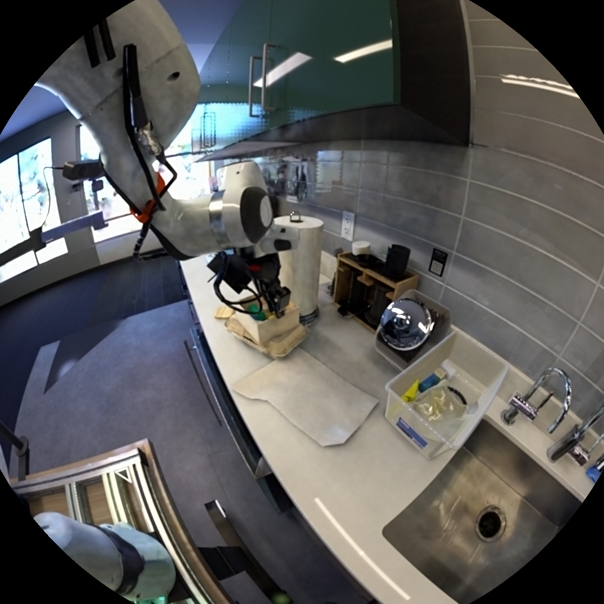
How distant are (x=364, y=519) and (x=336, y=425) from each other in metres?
0.22

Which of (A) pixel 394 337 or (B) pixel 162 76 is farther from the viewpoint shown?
(A) pixel 394 337

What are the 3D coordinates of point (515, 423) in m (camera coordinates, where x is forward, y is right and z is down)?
(0.395, 0.574, 0.329)

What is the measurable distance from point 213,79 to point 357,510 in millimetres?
1818

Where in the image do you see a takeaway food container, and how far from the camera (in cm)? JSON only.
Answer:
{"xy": [274, 348], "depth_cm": 60.4}

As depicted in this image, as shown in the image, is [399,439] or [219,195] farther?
[399,439]

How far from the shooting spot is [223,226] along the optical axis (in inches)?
11.86

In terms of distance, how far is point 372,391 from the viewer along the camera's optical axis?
21.58 inches

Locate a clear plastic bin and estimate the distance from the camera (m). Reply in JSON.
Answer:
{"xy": [476, 373], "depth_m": 0.519}

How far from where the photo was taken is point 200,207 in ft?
0.98

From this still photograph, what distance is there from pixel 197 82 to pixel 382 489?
628 millimetres

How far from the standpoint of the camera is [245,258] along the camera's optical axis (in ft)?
1.45

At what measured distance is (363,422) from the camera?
1.555ft

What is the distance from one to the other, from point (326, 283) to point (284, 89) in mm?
763

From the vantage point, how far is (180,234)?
30.7 centimetres

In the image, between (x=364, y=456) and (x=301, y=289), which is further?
(x=301, y=289)

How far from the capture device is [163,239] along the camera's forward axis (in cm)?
30.6

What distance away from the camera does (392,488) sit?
0.34 m

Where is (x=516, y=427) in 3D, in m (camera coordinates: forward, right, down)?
(0.385, 0.575, 0.335)

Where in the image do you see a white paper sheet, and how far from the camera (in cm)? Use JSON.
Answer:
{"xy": [307, 390], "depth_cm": 55.1}
